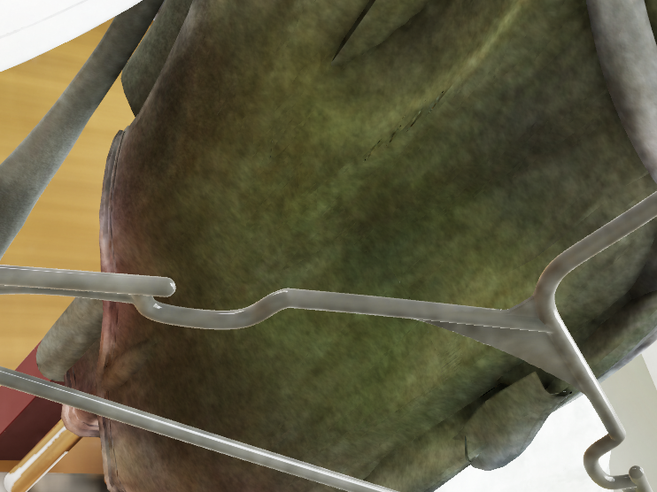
Say which is more distant from the camera: the clothes hanger at (547, 339) or the spot at pixel (205, 347).

spot at pixel (205, 347)

is the spot at pixel (656, 237) closer than 70 cm to the camera

yep

Is the spot at pixel (39, 223) farther from the camera than the spot at pixel (96, 482), or is it the other way around?

spot at pixel (39, 223)

How far off is the spot at pixel (626, 42) from whoever took this picture in centimetres? Leave out the unit.

42.4

Which is closer to the camera if you compare the spot at pixel (514, 233) and the spot at pixel (375, 481)?

spot at pixel (514, 233)

